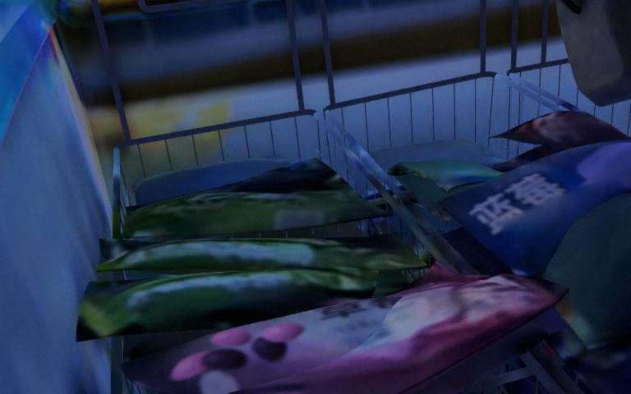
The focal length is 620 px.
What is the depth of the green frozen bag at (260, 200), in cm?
42.1
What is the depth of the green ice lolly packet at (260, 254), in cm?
36.9
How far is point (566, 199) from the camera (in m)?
0.33
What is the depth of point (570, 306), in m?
0.28
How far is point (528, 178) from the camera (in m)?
0.35
